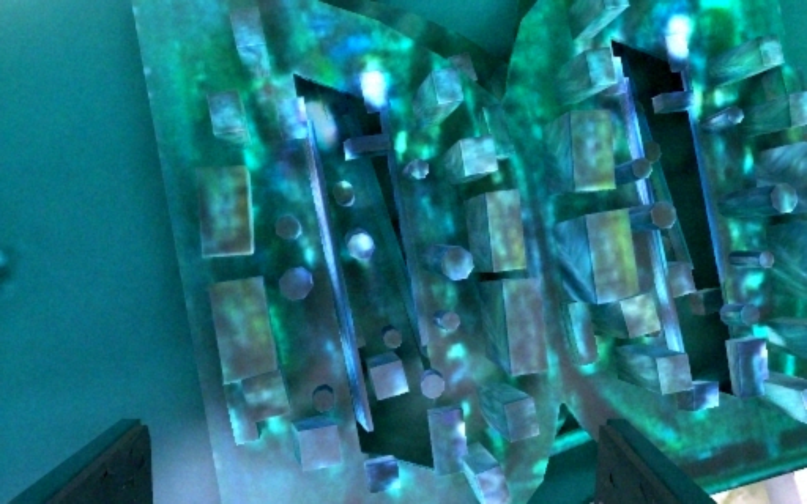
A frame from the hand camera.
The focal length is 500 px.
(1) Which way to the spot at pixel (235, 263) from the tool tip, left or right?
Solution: left
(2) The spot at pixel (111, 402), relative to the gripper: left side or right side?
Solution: left
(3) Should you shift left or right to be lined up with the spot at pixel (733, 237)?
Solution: right
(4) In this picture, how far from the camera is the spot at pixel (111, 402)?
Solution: 13.4 centimetres
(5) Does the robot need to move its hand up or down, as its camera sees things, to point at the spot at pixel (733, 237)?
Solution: up
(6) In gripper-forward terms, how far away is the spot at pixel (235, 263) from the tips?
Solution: 1.9 centimetres
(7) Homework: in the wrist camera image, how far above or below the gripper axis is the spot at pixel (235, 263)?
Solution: 4.2 centimetres up
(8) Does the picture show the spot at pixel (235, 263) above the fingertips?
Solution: yes
